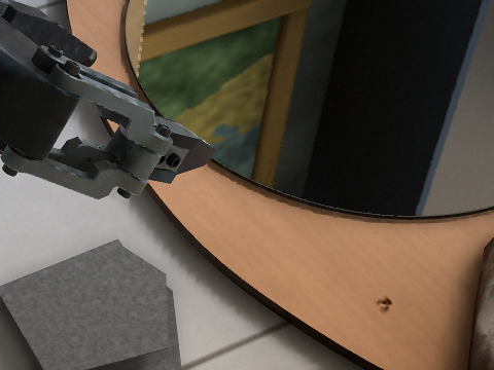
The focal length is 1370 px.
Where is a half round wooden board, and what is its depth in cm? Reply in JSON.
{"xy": [388, 282], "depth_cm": 77.8}
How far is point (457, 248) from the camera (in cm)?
80.1
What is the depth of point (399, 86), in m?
0.894
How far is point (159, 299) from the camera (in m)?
0.752
